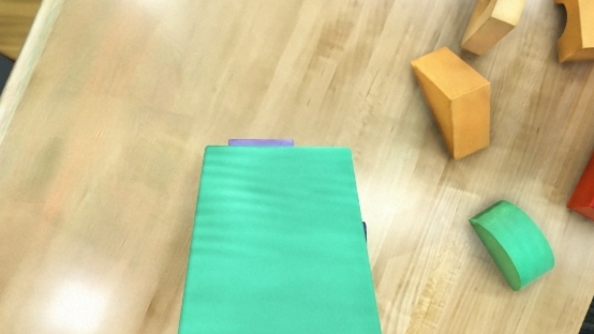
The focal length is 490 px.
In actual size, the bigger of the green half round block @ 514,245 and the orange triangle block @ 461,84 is the orange triangle block.
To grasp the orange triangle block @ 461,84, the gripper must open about 60 mm.
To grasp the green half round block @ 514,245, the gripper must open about 52 mm.
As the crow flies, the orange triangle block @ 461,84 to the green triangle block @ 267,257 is 380 mm.
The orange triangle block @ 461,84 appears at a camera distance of 428 mm.
